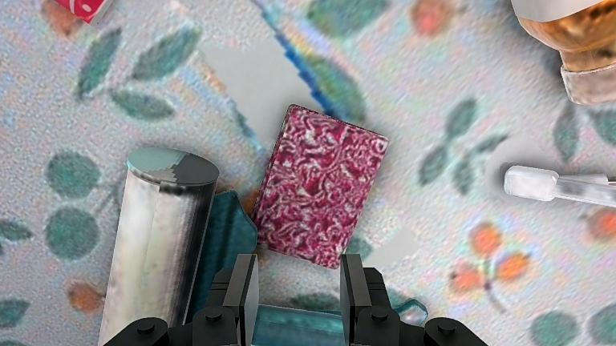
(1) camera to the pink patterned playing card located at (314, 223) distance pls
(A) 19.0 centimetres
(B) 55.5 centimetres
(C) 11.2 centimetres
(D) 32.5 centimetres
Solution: (D)
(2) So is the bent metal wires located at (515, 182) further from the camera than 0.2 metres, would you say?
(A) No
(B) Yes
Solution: (B)
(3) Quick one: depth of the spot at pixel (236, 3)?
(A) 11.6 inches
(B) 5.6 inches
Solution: (A)
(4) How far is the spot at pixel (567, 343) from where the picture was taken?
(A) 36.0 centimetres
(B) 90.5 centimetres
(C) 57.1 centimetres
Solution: (A)
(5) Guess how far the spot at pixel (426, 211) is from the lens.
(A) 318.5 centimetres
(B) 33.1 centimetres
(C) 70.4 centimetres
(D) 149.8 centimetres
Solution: (B)
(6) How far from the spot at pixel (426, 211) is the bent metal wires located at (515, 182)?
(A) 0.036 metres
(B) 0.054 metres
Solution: (B)
